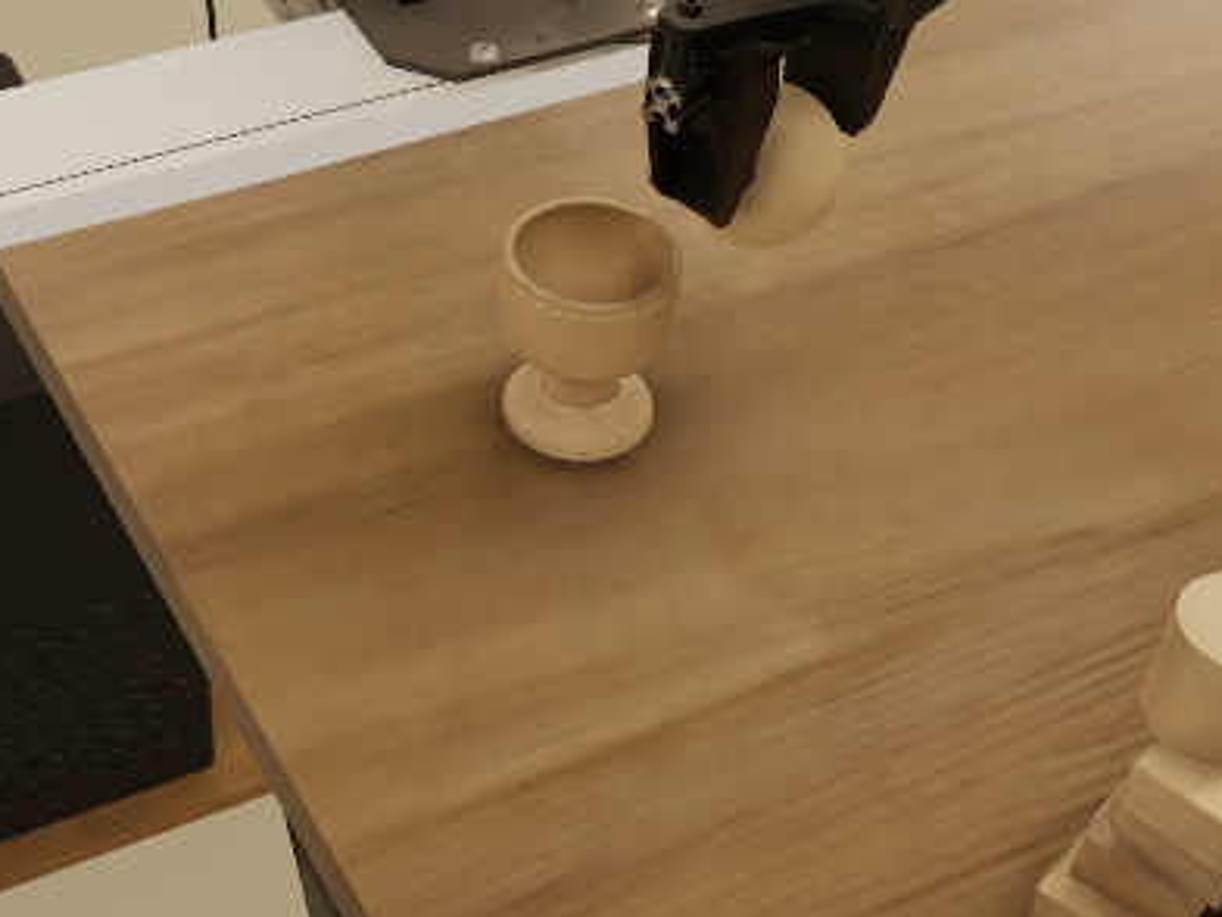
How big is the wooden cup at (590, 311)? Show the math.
Real size ≈ 7.0 cm
Edge pixels: (590, 197), (590, 460)
Size in the image = 460 − 197 = 263 px
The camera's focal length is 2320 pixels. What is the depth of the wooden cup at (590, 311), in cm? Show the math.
Distance = focal length × real size ÷ size in the image = 2320 × 7.0 ÷ 263 = 61.7 cm
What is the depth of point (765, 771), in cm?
55.8
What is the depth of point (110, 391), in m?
0.640
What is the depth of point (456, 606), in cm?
59.0
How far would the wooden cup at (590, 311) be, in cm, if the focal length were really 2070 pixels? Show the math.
Distance = focal length × real size ÷ size in the image = 2070 × 7.0 ÷ 263 = 55.1 cm
